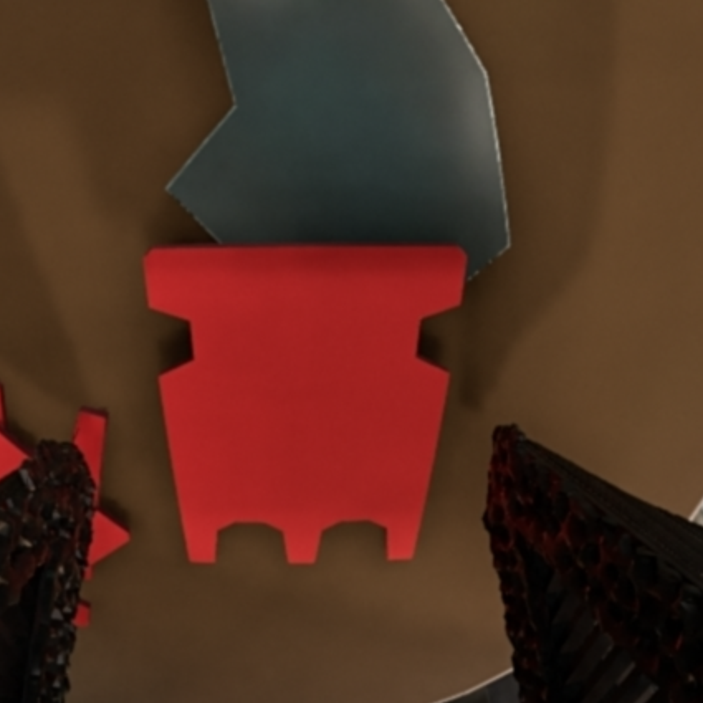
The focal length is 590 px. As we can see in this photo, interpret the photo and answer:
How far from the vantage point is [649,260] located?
10.1 centimetres

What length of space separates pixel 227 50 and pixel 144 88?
15 mm

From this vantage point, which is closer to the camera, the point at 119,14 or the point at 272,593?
the point at 119,14

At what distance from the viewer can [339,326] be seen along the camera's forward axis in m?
0.09

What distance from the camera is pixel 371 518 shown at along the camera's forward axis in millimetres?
120

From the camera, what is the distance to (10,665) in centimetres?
6.9

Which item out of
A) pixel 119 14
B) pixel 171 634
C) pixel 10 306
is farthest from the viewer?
pixel 171 634

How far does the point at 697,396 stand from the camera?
0.393 feet

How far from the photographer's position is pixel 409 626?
0.481 ft

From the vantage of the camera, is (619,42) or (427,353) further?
(427,353)

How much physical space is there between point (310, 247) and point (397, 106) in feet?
0.08

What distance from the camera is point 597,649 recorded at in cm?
7.1

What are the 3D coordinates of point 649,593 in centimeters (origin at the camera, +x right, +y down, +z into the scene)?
(3.2, 2.6, 5.4)

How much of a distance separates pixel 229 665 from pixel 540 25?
0.17 metres

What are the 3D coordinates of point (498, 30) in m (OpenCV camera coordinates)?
(0.024, -0.048, 0.079)

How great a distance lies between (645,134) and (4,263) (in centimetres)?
11.5

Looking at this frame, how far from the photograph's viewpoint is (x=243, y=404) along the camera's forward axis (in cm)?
10.1

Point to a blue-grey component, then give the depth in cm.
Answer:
[323, 141], 8.2 cm
